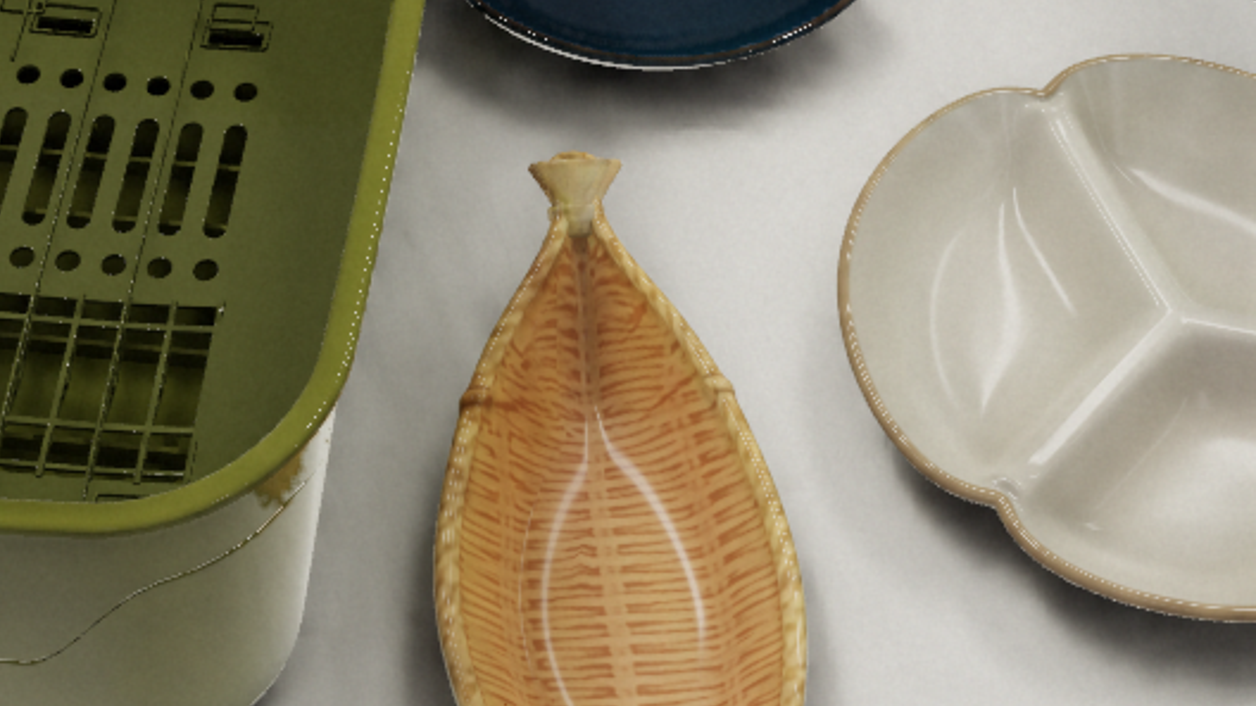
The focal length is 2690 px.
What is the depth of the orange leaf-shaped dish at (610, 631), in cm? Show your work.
Real span ≈ 9.7 cm
Opposite edges: (450, 452), (760, 452)
Span in the image = 760 − 450 = 310 px
Depth = focal length × real span ÷ span in the image = 2690 × 9.7 ÷ 310 = 84.2 cm
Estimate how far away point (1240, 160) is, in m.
0.924
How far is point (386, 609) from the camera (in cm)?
84.2
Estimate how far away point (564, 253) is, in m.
0.875
